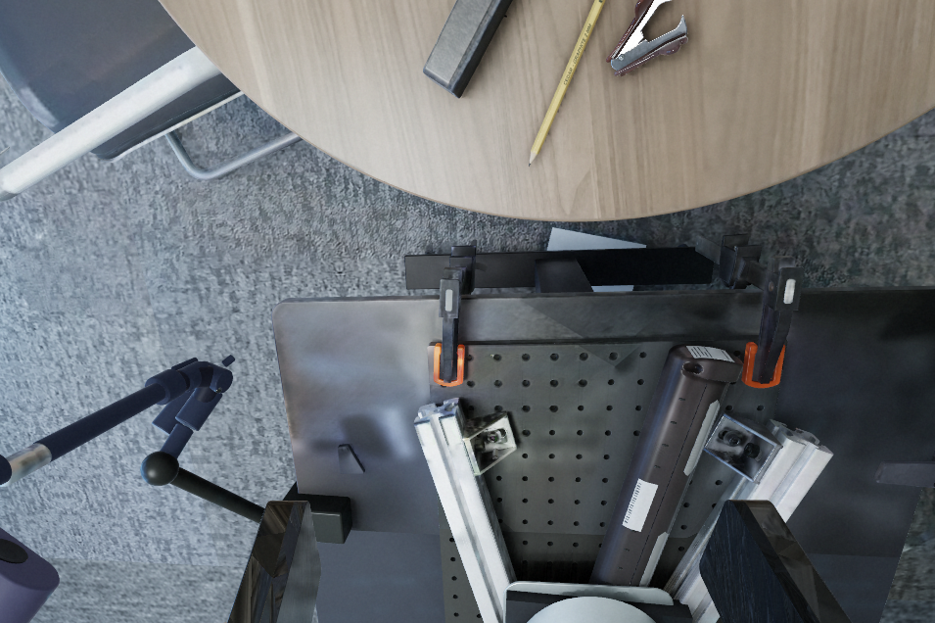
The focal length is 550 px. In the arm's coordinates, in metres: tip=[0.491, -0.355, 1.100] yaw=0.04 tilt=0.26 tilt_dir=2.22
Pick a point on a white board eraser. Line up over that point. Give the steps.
White board eraser: pixel (459, 54)
Where the gripper would land: (522, 192)
Gap right in the picture: about -0.052 m
Gap up in the picture: about 0.141 m
Picture right, in the arm's axes = (cos(yaw), sin(yaw)) = (cos(0.04), sin(0.04)) = (0.999, 0.040)
Picture up, in the arm's axes = (-sin(yaw), cos(yaw)) = (-0.040, 0.999)
Move = gap right * picture right + gap up * picture up = -0.052 * (0.999, 0.040) + 0.141 * (-0.040, 0.999) = (-0.058, 0.139) m
Target = tip + move = (0.491, -0.355) + (-0.058, 0.139) = (0.433, -0.216) m
Length of the move = sqrt((-0.058)^2 + 0.139^2) = 0.151 m
Lined up already (within 0.02 m)? 0.151 >= 0.02, so no
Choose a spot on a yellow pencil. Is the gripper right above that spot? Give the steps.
Yellow pencil: pixel (570, 68)
Where the gripper would land: (522, 192)
Gap right in the picture: about 0.033 m
Gap up in the picture: about 0.136 m
Picture right, in the arm's axes = (cos(yaw), sin(yaw)) = (cos(0.04), sin(0.04)) = (0.999, 0.040)
Picture up, in the arm's axes = (-sin(yaw), cos(yaw)) = (-0.040, 0.999)
Move = gap right * picture right + gap up * picture up = 0.033 * (0.999, 0.040) + 0.136 * (-0.040, 0.999) = (0.028, 0.137) m
Target = tip + move = (0.491, -0.355) + (0.028, 0.137) = (0.519, -0.218) m
Length of the move = sqrt(0.028^2 + 0.137^2) = 0.140 m
Lined up (within 0.02 m)? 0.140 >= 0.02, so no
